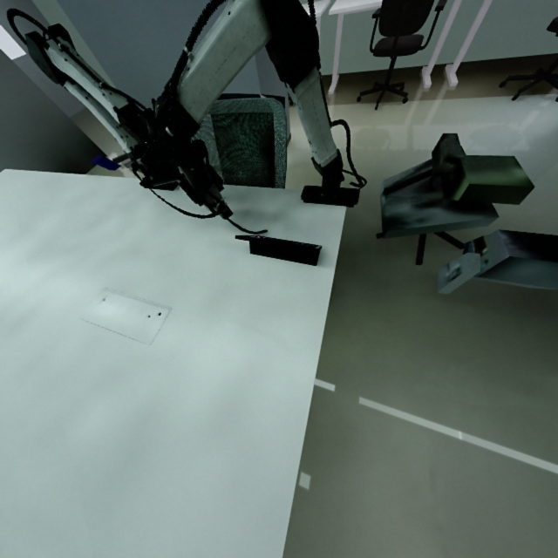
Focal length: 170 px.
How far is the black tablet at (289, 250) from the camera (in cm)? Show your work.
Physical span ~ 22.3 cm
Edges: (249, 244), (319, 255)
Apparent span = sqrt((319 - 249)**2 + (255 - 244)**2) = 71 px
Distance from the camera = focal length * physical span / apparent span = 170 * 22.3 / 71 = 53.4 cm
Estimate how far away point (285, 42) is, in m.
0.27
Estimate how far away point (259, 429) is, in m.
0.36
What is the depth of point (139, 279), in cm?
58.9
